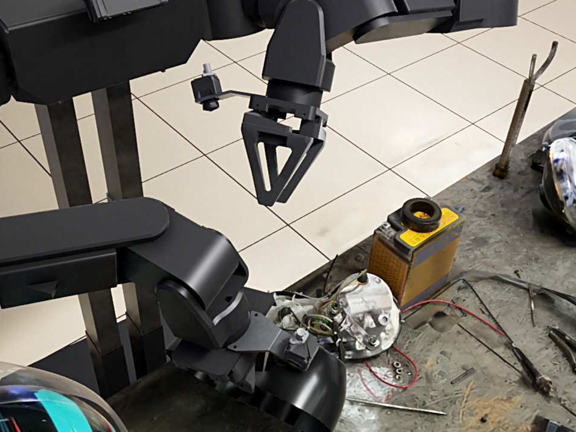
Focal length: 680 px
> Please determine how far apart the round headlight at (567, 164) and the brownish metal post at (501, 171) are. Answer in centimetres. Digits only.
16.2
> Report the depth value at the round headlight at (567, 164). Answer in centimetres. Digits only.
105.7
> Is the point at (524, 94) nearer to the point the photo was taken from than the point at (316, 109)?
no
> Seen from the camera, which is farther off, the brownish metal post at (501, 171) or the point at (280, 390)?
brownish metal post at (501, 171)
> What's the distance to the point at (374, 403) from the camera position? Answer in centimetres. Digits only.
85.3
